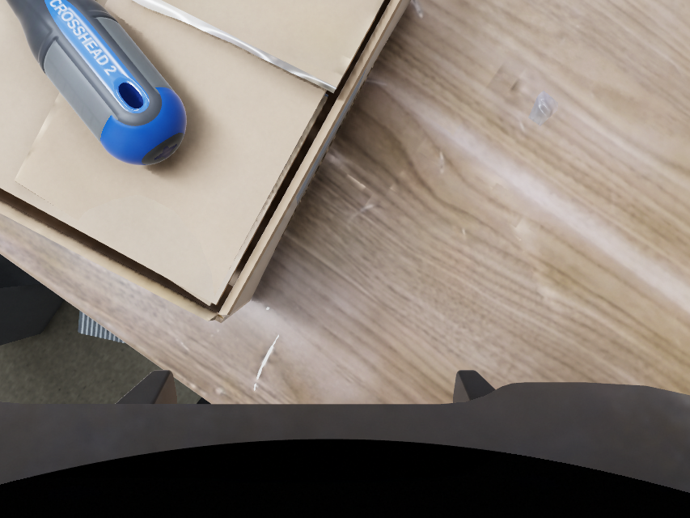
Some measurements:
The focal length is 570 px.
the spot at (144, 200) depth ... 231 mm
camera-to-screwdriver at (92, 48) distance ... 196 mm
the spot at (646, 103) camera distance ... 351 mm
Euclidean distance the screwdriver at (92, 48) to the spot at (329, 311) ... 197 mm
